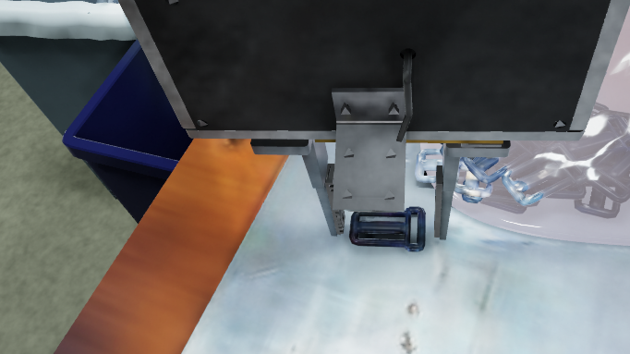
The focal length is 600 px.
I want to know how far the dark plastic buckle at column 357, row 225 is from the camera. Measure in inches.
13.7

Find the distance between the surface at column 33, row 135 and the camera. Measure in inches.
59.8

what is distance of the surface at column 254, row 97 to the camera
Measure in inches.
9.1

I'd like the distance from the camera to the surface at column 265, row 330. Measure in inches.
12.8

